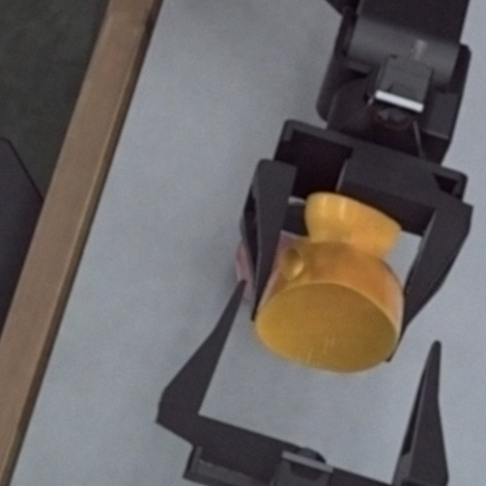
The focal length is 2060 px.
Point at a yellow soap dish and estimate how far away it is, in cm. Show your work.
Position in the image: (324, 293)
Edges: (277, 265), (402, 307)
Apparent size = sqrt((402 - 277)**2 + (307 - 265)**2) = 132 px
Real size ~ 6.6 cm
Depth = focal length * real size / apparent size = 2060 * 6.6 / 132 = 103.0 cm
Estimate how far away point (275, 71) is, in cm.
132.5
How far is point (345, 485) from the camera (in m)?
1.042
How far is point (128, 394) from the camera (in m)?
1.253
